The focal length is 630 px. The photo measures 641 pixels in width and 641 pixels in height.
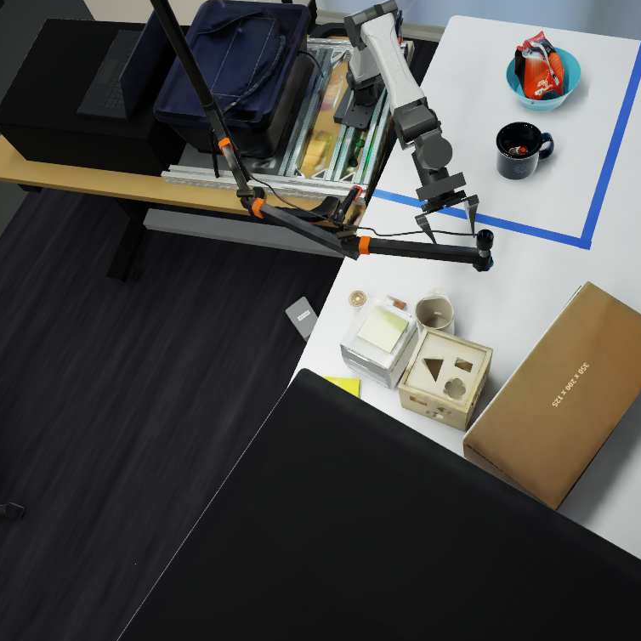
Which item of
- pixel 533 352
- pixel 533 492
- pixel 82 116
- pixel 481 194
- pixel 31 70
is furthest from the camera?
pixel 31 70

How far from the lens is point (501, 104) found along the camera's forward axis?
1616mm

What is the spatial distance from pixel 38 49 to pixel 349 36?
99.6 centimetres

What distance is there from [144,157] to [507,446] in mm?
1171

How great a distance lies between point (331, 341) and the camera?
56.68 inches

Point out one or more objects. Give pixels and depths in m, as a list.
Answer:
- snack bag [541,56]: 1.510 m
- laptop [102,96]: 1.658 m
- wooden shape sorter box [456,411]: 1.196 m

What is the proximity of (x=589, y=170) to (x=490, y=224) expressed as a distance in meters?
0.27

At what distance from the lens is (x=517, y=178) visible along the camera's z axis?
151.1 centimetres

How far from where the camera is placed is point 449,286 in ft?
4.72

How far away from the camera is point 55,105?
169.6cm

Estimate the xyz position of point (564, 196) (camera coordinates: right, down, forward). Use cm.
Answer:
(57.1, -28.9, 147.6)

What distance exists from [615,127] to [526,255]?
0.41 m

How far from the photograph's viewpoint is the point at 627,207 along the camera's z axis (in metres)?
1.44

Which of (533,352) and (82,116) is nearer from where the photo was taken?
(533,352)

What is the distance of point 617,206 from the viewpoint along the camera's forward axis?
4.727 ft

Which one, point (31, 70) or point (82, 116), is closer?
point (82, 116)

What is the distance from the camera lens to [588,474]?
122.4 cm

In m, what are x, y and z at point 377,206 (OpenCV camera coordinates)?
(0.140, -0.283, 1.564)
